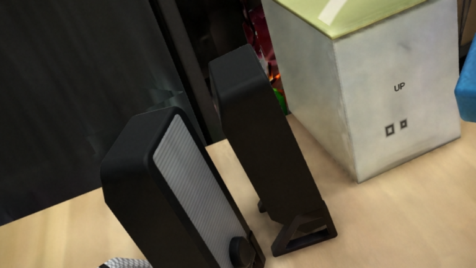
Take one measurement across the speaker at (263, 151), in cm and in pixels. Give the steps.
Real size: about 4.4 cm
Opposite edges: (239, 161), (295, 138)
Size in pixels = sqrt((295 - 239)^2 + (161 - 138)^2) = 61 px
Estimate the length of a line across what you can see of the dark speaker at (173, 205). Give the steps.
Real size: about 8.1 cm
Opposite edges: (127, 232), (222, 178)
Size in pixels = sqrt((222 - 127)^2 + (232 - 178)^2) = 109 px
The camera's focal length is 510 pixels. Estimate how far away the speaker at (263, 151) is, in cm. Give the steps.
Depth = focal length * real size / size in pixels = 510 * 4.4 / 61 = 36.8 cm
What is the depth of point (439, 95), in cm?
45.2
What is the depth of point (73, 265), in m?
0.495
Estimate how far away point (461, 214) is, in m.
0.412
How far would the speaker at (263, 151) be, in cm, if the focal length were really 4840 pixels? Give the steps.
Depth = focal length * real size / size in pixels = 4840 * 4.4 / 61 = 349.1 cm
